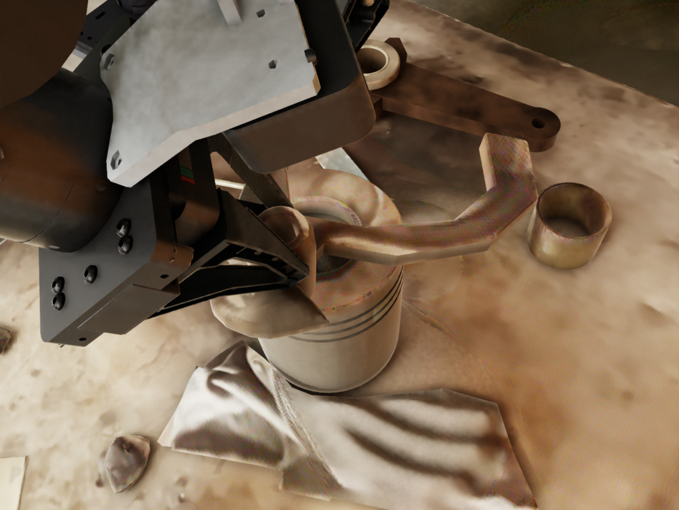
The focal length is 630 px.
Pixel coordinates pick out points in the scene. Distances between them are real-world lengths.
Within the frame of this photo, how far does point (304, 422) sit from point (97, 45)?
0.308m

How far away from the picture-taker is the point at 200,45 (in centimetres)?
17.8

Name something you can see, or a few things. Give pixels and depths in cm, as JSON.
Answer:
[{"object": "brown metal bushing", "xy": [571, 255], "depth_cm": 51.6}, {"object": "grey rag", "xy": [418, 447], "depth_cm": 44.4}]

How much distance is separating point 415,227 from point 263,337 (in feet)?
0.301

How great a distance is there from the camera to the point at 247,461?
457mm

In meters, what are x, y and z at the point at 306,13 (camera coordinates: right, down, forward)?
(-0.010, -0.070, 0.182)

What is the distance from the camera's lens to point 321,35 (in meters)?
0.177

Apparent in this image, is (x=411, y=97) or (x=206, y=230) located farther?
(x=411, y=97)

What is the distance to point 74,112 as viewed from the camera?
0.603 ft

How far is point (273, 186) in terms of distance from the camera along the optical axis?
0.895ft

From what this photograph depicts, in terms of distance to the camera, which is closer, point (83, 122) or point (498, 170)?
point (83, 122)

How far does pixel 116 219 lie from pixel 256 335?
0.354 ft

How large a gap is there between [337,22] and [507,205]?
6.86 inches

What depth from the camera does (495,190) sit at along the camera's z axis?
0.328 meters

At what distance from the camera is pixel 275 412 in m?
0.460

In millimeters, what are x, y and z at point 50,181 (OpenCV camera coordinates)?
(-82, -21, 180)

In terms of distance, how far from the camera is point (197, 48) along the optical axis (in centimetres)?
17.8
